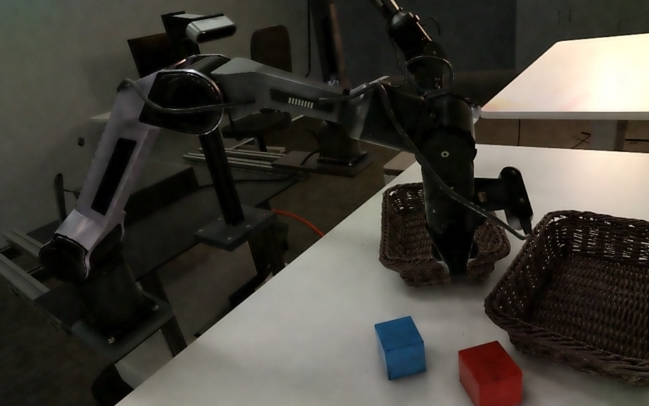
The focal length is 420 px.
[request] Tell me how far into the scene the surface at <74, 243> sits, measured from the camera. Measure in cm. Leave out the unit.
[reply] 49.5
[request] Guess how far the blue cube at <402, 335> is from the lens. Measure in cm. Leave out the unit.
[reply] 51.2
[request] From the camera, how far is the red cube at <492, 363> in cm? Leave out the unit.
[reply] 45.4
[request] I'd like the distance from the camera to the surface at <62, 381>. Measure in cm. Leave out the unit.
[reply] 168.8
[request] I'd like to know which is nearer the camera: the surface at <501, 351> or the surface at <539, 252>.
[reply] surface at <501, 351>
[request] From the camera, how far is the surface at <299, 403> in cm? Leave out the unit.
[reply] 50.9
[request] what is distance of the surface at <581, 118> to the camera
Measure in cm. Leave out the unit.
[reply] 126.4
